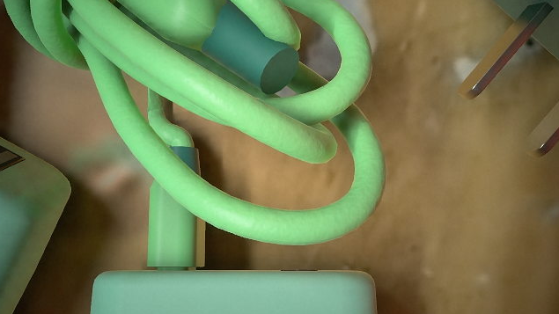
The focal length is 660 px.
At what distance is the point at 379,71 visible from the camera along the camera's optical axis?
108 millimetres

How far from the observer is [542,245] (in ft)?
0.376

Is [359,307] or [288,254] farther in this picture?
[288,254]

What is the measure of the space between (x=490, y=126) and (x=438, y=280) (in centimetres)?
2.8

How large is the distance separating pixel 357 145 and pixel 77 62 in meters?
0.040

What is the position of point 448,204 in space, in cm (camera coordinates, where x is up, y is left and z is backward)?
(-0.8, -2.9, -11.3)

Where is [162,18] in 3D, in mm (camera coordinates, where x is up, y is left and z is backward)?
(15, 12, -70)

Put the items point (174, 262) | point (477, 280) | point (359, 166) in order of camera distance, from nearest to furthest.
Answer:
point (359, 166) → point (174, 262) → point (477, 280)

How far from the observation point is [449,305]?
4.58 inches

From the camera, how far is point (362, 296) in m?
0.090

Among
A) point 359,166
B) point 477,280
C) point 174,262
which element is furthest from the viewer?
point 477,280

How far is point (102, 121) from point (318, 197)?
3.8 cm

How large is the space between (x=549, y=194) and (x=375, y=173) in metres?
0.055

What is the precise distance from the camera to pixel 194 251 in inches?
3.79

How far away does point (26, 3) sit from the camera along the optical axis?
0.084m

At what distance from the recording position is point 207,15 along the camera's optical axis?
7.0 cm

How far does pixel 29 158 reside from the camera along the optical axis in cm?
10.4

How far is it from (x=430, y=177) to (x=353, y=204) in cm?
4.7

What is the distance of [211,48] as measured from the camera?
0.072m

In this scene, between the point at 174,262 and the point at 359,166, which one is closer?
the point at 359,166

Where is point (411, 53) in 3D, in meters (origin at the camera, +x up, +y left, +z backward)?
(0.017, -0.022, -0.108)

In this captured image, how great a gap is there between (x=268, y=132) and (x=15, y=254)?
0.045 meters

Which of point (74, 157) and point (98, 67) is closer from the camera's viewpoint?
point (98, 67)
